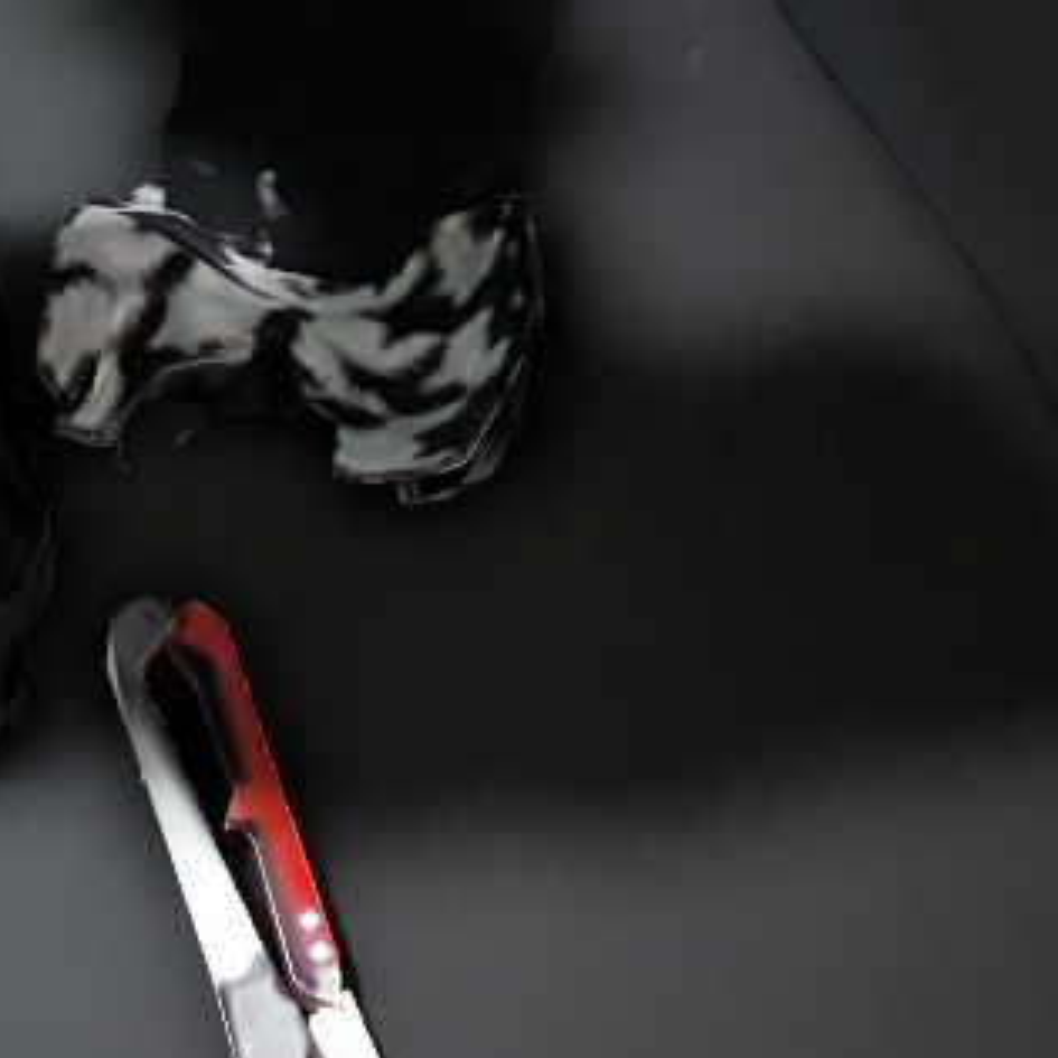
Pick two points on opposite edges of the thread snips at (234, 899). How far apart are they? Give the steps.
True size ≈ 2.0 cm
Endpoints: (188, 916), (310, 873)
Apparent size = √((310 − 188)² + (916 − 873)²) = 129 px
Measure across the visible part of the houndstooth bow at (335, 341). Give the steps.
True size ≈ 8.5 cm
Endpoints: (40, 325), (543, 353)
Apparent size = √((543 − 40)² + (353 − 325)²) = 504 px
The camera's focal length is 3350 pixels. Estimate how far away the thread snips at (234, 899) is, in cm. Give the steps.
Depth = focal length × true size ÷ apparent size = 3350 × 2.0 ÷ 129 = 51.9 cm
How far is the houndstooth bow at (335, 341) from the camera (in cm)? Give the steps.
Depth = focal length × true size ÷ apparent size = 3350 × 8.5 ÷ 504 = 56.5 cm
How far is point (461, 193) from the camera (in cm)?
57.8
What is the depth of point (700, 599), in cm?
55.1
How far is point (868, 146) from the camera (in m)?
0.591
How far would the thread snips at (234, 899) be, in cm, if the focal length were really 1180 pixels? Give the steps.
Depth = focal length × true size ÷ apparent size = 1180 × 2.0 ÷ 129 = 18.3 cm
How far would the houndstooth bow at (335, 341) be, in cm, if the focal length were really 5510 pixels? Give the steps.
Depth = focal length × true size ÷ apparent size = 5510 × 8.5 ÷ 504 = 92.9 cm
